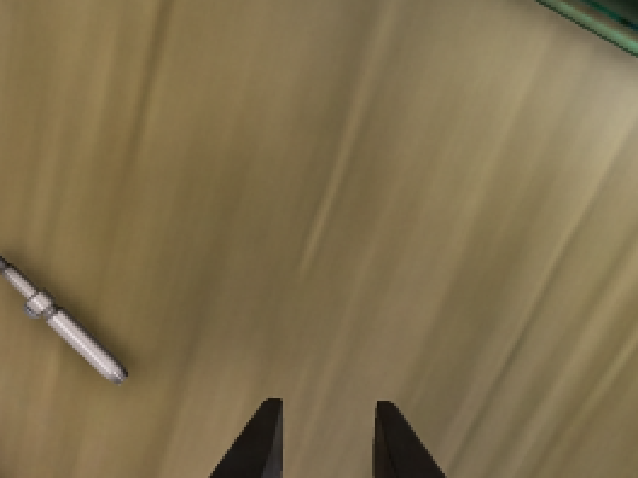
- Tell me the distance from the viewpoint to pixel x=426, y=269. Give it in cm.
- 15.5 centimeters.
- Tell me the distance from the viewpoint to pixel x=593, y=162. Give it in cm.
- 14.0 centimeters.
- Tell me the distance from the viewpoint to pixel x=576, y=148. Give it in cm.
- 13.9 centimeters.
